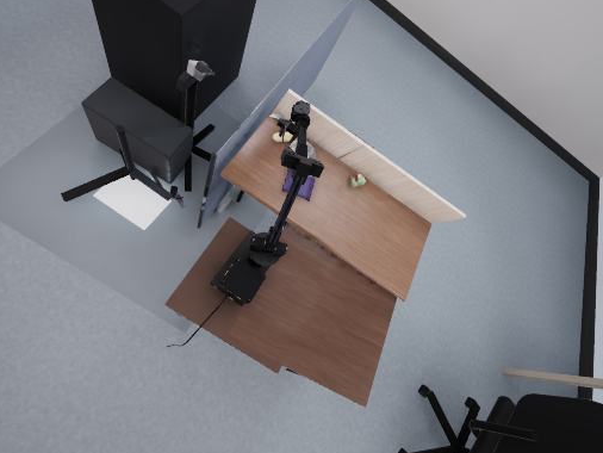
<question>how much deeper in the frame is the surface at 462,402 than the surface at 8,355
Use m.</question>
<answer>0.69</answer>
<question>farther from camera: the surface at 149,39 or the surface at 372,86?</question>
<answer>surface at 372,86</answer>
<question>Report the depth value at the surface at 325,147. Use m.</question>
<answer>1.21</answer>
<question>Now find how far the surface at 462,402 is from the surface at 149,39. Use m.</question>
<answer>2.57</answer>
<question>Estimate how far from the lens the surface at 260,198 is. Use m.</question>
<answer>1.06</answer>
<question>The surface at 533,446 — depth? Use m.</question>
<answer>1.18</answer>
